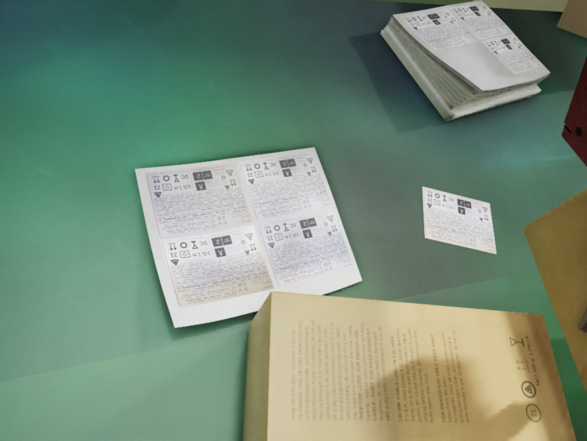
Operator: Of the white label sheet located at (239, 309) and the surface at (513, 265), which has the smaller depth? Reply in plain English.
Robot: Looks like the white label sheet located at (239, 309).
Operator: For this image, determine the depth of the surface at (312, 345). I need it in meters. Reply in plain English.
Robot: The camera is 0.288 m from the surface at (312, 345).
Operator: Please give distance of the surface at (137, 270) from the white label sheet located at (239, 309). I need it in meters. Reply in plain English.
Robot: 0.088 m or so.
